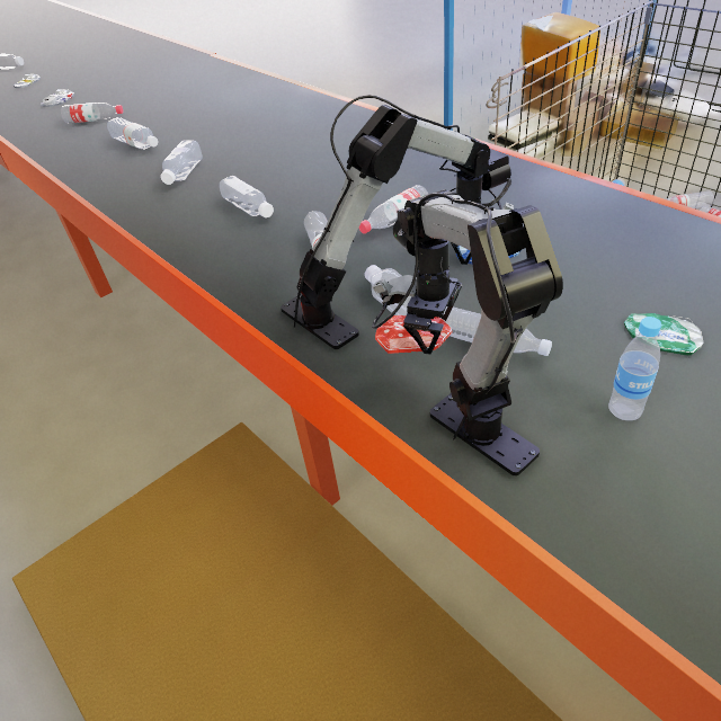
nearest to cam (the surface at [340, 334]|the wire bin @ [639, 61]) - the surface at [340, 334]
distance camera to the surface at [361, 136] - 120cm
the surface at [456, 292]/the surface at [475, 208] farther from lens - the surface at [456, 292]
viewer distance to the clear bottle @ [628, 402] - 105cm
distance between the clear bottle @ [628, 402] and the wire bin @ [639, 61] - 193cm
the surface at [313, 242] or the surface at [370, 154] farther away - the surface at [313, 242]
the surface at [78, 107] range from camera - 233cm
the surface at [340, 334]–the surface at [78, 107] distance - 169cm
